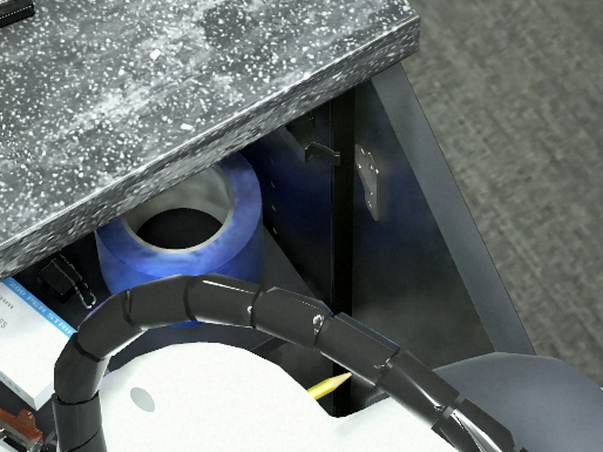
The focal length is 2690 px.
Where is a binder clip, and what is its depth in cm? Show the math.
Pixel: (67, 277)
Endpoints: (55, 299), (80, 273)
Size in pixels = sqrt((80 - 55)**2 + (299 - 273)**2) = 36 px
True size ~ 2.5 cm
Depth = focal length * true size / size in pixels = 2690 * 2.5 / 36 = 186.8 cm
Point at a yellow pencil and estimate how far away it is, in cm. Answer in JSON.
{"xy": [333, 382], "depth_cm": 152.1}
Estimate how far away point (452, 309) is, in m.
1.455
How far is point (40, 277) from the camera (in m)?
1.790
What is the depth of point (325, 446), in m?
0.836
